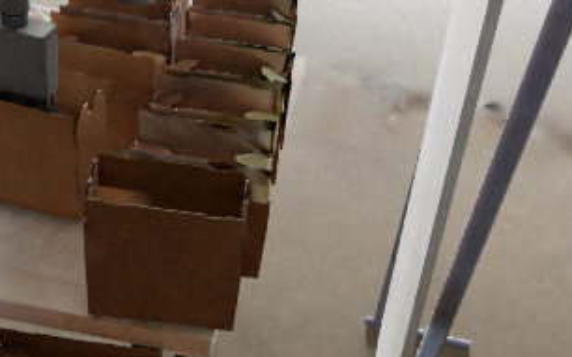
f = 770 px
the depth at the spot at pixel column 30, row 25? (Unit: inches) Approximately 40.1 inches.
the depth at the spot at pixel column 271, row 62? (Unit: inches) Approximately 50.0 inches.
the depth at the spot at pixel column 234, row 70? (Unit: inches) Approximately 50.5 inches.
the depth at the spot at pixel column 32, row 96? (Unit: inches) Approximately 41.4 inches.
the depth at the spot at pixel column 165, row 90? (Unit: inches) Approximately 46.8 inches.
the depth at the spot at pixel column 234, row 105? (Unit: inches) Approximately 47.0 inches.
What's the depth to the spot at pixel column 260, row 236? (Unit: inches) About 41.7 inches from the camera.
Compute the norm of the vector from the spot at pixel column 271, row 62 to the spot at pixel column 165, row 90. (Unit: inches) I get 7.4 inches.
